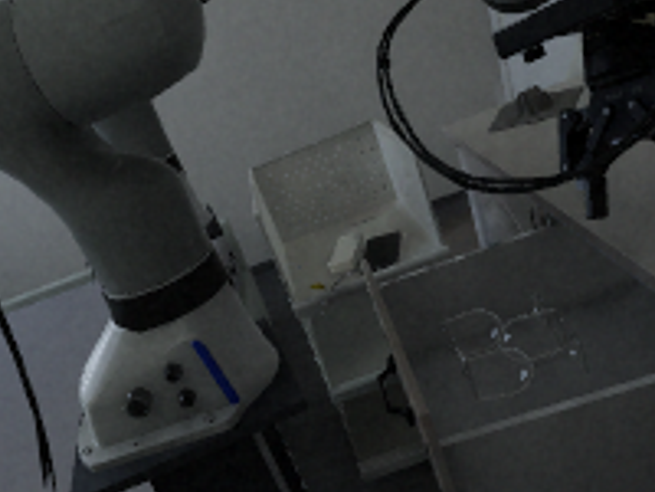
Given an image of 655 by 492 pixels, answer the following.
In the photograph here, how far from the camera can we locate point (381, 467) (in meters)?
1.449

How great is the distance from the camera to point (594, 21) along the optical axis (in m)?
0.540

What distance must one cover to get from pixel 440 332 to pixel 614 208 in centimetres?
28.9

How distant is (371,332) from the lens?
1586 mm

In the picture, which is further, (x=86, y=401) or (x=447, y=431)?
(x=447, y=431)

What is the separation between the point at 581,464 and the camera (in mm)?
593

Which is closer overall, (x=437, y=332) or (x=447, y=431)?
(x=447, y=431)

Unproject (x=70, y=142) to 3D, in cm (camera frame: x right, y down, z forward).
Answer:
(-21.7, -8.3, 53.7)

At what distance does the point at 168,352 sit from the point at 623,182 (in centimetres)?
55.8

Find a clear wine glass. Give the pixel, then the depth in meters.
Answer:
(489, 326), 0.876 meters

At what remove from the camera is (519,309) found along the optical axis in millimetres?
935

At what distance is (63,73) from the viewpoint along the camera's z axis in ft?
1.605

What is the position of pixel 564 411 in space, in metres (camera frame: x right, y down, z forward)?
(0.203, 0.148, 0.571)

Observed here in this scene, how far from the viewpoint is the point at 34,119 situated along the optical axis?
507 millimetres

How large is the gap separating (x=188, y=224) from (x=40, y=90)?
6.20 inches

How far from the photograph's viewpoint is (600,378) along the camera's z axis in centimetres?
78.1

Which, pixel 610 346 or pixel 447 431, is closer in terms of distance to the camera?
pixel 447 431

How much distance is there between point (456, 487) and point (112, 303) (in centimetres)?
35.8
